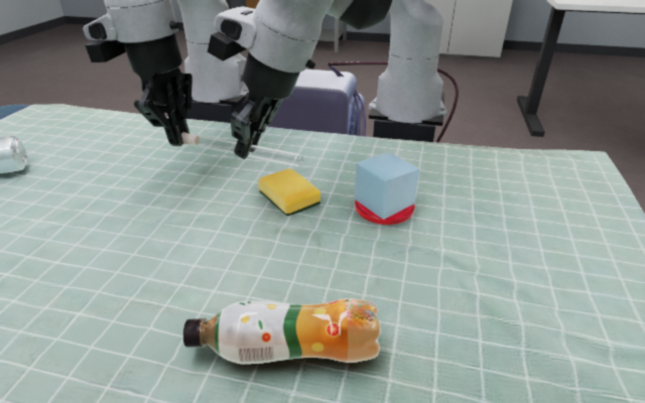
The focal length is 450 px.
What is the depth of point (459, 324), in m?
0.542
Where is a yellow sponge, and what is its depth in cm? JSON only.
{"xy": [289, 196], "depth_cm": 71.6}
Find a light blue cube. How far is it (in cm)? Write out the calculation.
Location: (393, 183)
Edge pixels: (354, 181), (416, 190)
Size in pixels = √((416 - 354)² + (190 - 181)²) = 63 px
Real size ≈ 9.8 cm
Distance from the camera = focal length · real size / size in pixels = 450 · 9.8 / 63 = 70.0 cm
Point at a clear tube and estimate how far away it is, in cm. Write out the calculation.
Location: (265, 152)
Edge pixels: (249, 150), (303, 161)
Size in pixels = √((303 - 249)² + (161 - 150)²) = 55 px
Real size ≈ 8.8 cm
Distance from the camera = focal length · real size / size in pixels = 450 · 8.8 / 55 = 72.0 cm
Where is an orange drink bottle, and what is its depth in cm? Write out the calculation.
Location: (247, 343)
Edge pixels: (199, 332), (380, 330)
Size in pixels = √((380 - 199)² + (332 - 330)²) = 181 px
Real size ≈ 19.0 cm
Distance from the camera = focal length · real size / size in pixels = 450 · 19.0 / 181 = 47.2 cm
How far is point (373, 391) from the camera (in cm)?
46.5
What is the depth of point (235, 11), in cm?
59.7
